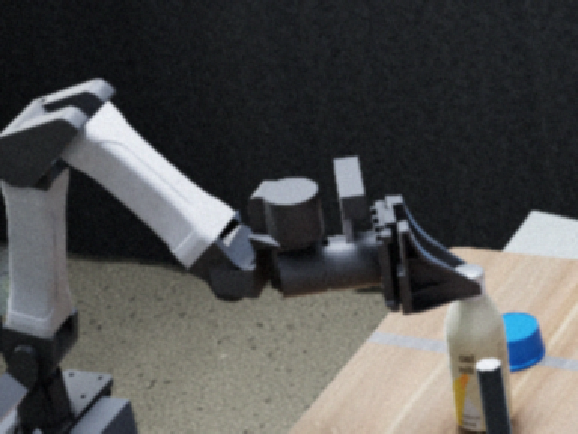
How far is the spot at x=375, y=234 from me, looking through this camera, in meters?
Roughly 2.35 m from the viewpoint.

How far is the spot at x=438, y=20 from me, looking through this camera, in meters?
Roughly 4.07 m from the viewpoint.

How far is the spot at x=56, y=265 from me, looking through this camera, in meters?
Roughly 2.49 m from the viewpoint.

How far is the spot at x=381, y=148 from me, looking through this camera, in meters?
Roughly 4.28 m from the viewpoint.

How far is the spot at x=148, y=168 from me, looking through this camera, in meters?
Roughly 2.38 m from the viewpoint.

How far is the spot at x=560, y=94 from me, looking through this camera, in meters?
Roughly 4.02 m from the viewpoint.

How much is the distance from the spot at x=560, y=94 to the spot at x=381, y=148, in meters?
approx 0.41 m

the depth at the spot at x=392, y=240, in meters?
Approximately 2.33 m.

